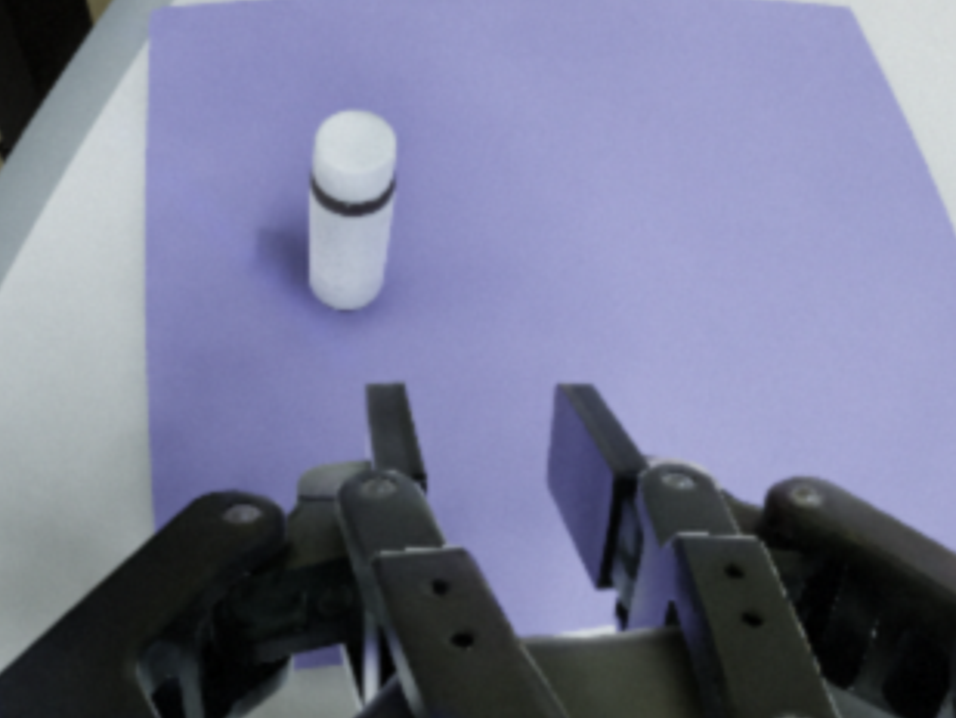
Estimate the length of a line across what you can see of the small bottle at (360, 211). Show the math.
Actual span ≈ 2.3 cm
Opposite edges: (310, 211), (392, 211)
Span in the image = 392 - 310 = 82 px
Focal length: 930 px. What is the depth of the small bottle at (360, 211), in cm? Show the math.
Distance = focal length * actual span / span in the image = 930 * 2.3 / 82 = 26.1 cm
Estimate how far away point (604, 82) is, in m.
0.339
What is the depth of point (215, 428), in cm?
28.5
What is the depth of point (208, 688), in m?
0.120
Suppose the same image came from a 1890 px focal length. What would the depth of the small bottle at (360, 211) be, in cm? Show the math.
Distance = focal length * actual span / span in the image = 1890 * 2.3 / 82 = 53.0 cm
